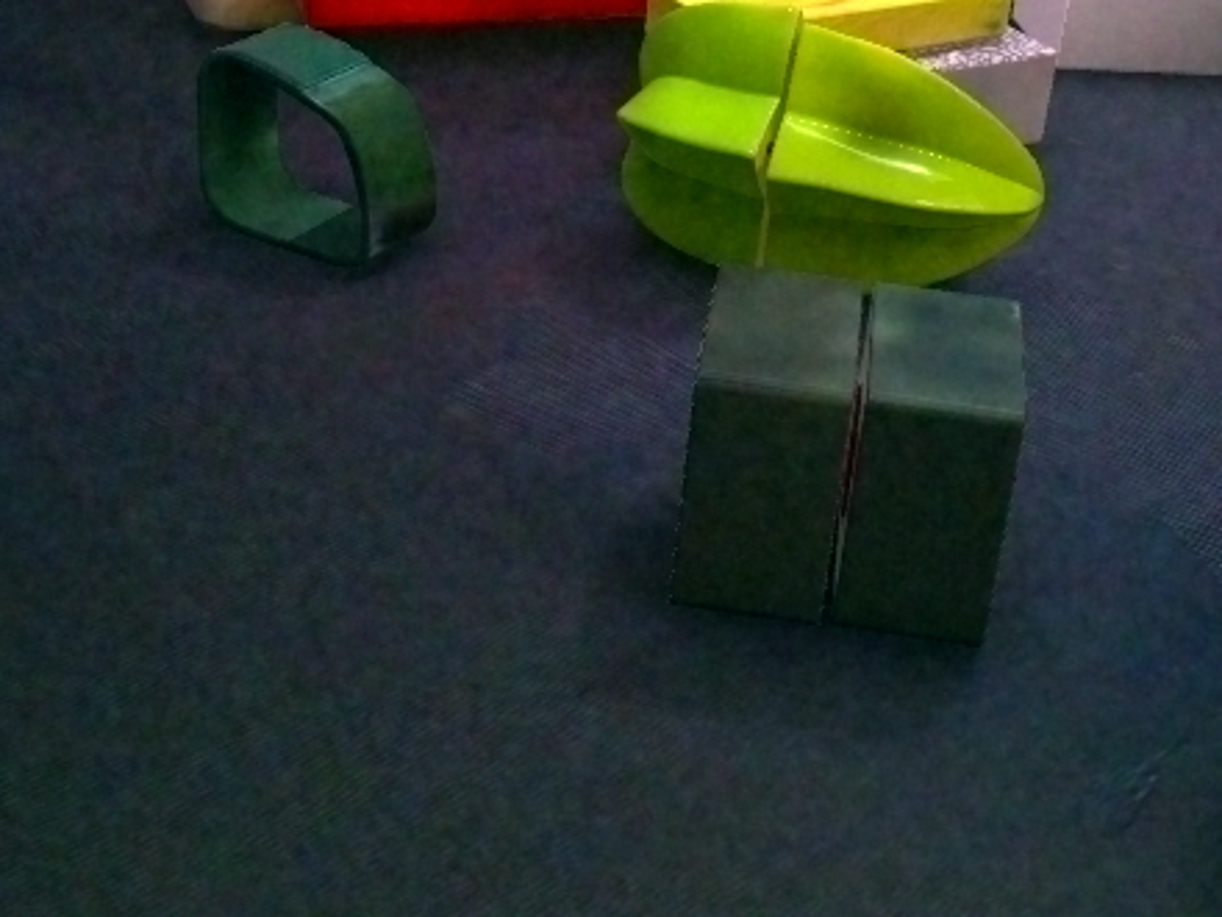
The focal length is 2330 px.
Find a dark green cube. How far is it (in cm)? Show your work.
Position in the image: (942, 370)
Endpoints: (907, 635), (958, 292)
Size in the image = √((958 - 907)² + (635 - 292)²) = 347 px
Real size ≈ 5.0 cm
Distance = focal length · real size / size in the image = 2330 · 5.0 / 347 = 33.6 cm
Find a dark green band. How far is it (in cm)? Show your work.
Position in the image: (295, 56)
Endpoints: (197, 144), (430, 144)
Size in the image = 430 - 197 = 233 px
Real size ≈ 4.2 cm
Distance = focal length · real size / size in the image = 2330 · 4.2 / 233 = 42.0 cm
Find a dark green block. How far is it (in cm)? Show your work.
Position in the image: (756, 451)
Endpoints: (741, 616), (791, 272)
Size in the image = √((791 - 741)² + (616 - 272)²) = 348 px
Real size ≈ 5.0 cm
Distance = focal length · real size / size in the image = 2330 · 5.0 / 348 = 33.5 cm
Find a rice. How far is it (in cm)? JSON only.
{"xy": [1162, 6], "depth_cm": 53.2}
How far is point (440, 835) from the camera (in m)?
0.278
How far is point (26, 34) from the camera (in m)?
0.499
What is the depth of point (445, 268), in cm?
41.6
